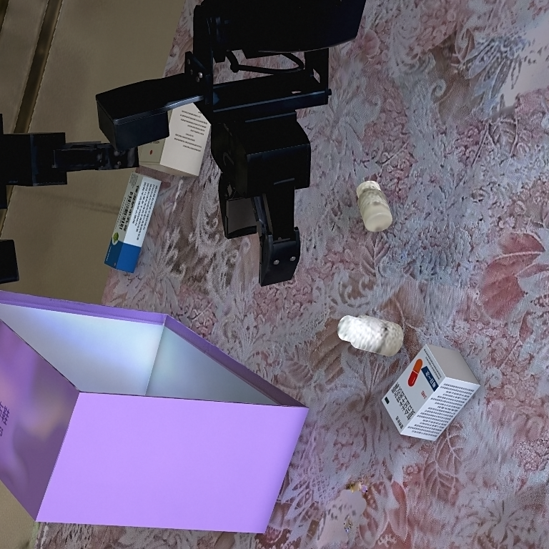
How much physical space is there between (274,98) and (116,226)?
2.140 ft

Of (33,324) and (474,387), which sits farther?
(33,324)

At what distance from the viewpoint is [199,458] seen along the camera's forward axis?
1510 millimetres

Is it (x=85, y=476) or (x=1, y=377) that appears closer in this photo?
(x=85, y=476)

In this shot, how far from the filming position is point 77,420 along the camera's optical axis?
1.435m

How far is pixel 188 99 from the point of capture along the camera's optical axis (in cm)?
124.9

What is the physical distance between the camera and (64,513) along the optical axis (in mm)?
1460

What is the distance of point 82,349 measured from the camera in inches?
69.20

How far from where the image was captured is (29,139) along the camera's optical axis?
169.7cm

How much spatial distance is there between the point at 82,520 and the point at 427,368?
34.1cm

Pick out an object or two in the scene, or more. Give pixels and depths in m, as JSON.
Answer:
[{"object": "small cream bottle", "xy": [372, 191], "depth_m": 1.516}, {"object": "purple shoe box", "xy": [86, 417], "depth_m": 1.438}, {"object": "small white medicine carton", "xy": [434, 393], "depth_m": 1.358}, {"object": "small white bottle", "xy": [362, 334], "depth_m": 1.438}]

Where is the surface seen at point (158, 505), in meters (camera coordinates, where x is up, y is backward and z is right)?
(-0.208, -1.504, -0.104)

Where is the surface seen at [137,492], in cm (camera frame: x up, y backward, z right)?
(-19.4, -148.9, -12.2)

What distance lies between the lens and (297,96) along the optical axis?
1.284 metres

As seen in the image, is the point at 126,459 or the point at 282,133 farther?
the point at 126,459

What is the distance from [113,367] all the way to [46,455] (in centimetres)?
33.4

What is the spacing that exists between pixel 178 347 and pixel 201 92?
0.559 metres

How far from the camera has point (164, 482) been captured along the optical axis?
4.920 ft
